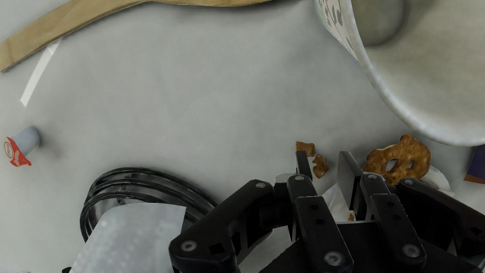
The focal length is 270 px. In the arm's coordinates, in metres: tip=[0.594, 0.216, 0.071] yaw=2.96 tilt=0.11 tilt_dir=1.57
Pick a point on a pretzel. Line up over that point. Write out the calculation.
Pretzel: pixel (405, 157)
Going straight down, the gripper lands at: (315, 145)
Offset right in the image ≈ 0.067 m
Offset up in the image ≈ -0.001 m
Image right, in the arm's axes = (cos(yaw), sin(yaw)) = (cos(2.96), sin(2.96)) = (-0.984, 0.181)
Image up, in the arm's axes = (-sin(yaw), cos(yaw)) = (-0.181, -0.984)
Move = offset right × image right + offset up × image up = 0.067 × (-0.984, 0.181) + (-0.001) × (-0.181, -0.984) = (-0.066, 0.013) m
New position = tip + move = (0.594, 0.216) + (-0.066, 0.013) = (0.528, 0.229) m
Distance to move = √((-0.066)² + 0.013²) = 0.067 m
Lined up to begin with (within 0.02 m)? 0.067 ≥ 0.02, so no
